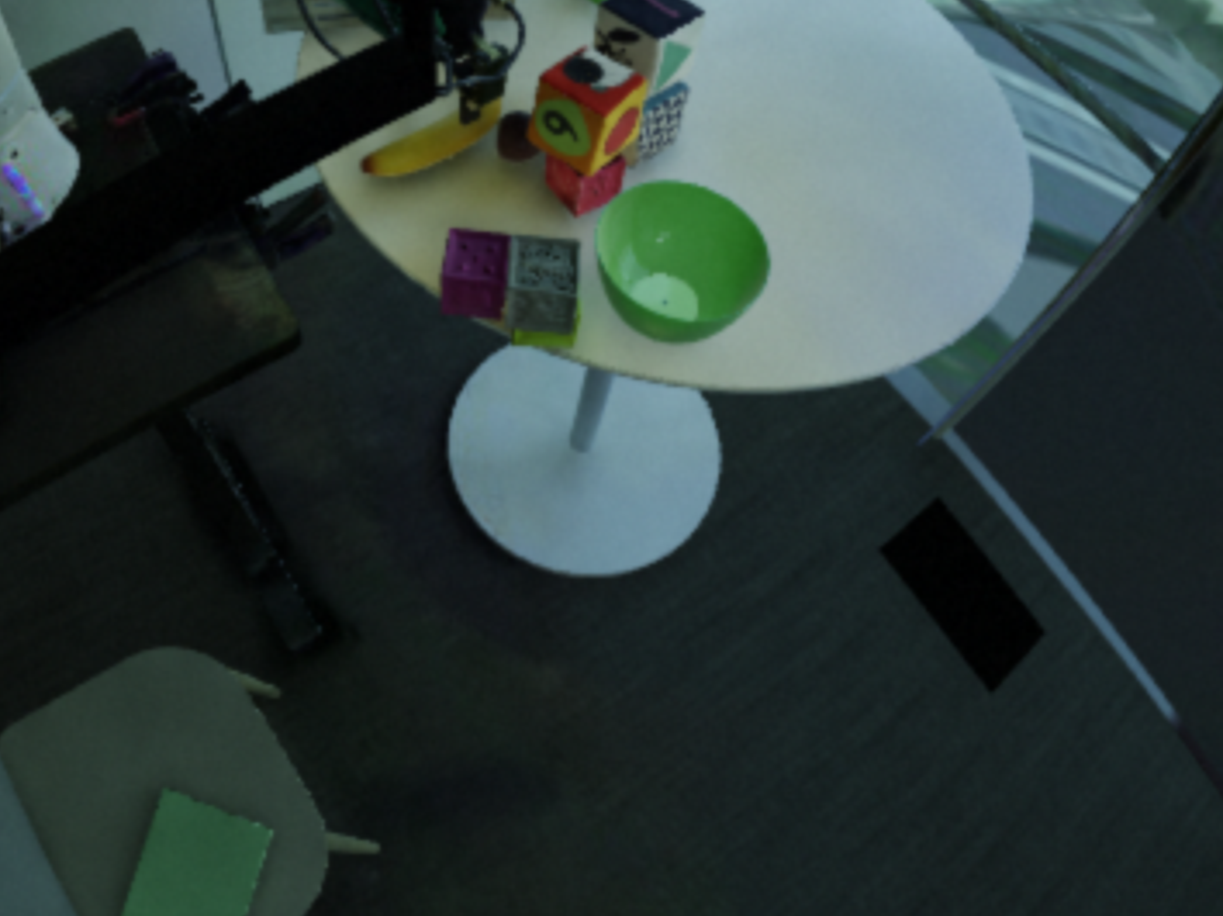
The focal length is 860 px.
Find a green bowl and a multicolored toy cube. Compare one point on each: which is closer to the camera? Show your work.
Green bowl: pixel (703, 278), depth ≈ 79.1 cm
Multicolored toy cube: pixel (585, 98), depth ≈ 71.7 cm
Compare the depths: 71.7 < 79.1
Closer to the camera: multicolored toy cube
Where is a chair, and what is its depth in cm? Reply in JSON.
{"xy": [19, 855], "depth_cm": 91.9}
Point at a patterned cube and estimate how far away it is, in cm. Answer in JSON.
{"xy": [633, 15], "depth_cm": 75.0}
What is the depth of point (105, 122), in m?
0.87
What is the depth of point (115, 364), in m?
0.73
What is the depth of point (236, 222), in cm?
82.4
